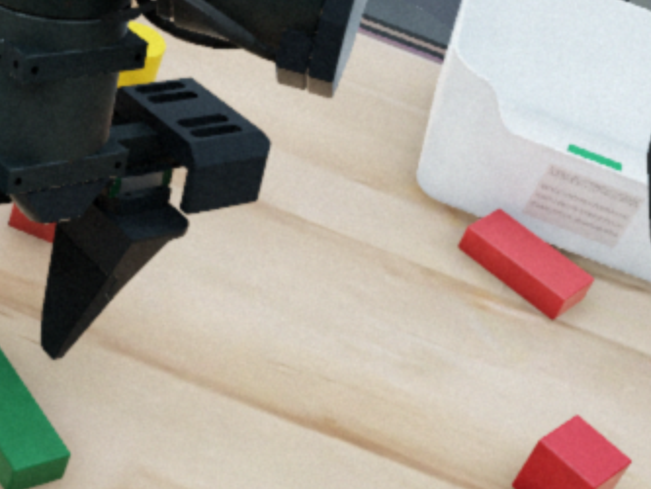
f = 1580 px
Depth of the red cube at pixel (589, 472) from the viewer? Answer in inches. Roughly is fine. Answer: around 26in
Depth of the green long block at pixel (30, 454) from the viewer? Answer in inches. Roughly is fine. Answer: around 23in
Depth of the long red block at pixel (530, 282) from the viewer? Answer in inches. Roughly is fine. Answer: around 31in
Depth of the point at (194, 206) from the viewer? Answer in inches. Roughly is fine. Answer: around 23in
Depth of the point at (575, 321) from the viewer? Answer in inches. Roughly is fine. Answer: around 31in
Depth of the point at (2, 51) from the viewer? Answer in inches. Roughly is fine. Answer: around 20in
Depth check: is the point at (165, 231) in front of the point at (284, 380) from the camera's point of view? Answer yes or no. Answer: yes
